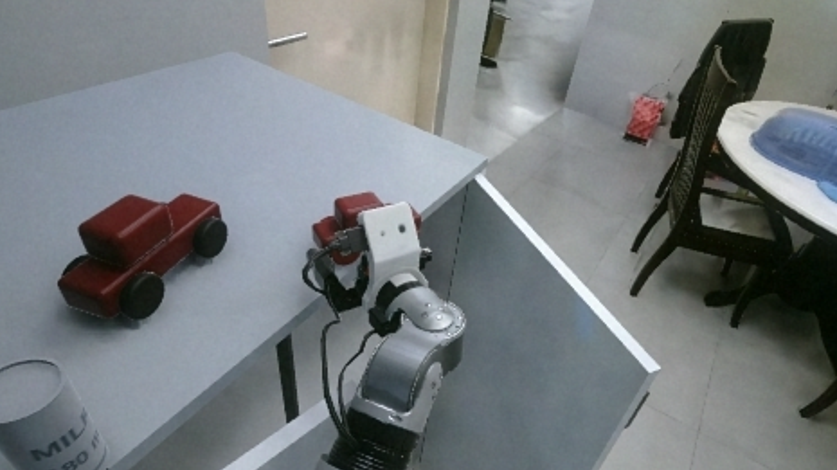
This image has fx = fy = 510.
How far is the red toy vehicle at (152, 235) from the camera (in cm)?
49.8
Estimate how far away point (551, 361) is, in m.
0.734
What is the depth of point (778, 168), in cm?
183.5
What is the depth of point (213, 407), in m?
0.780
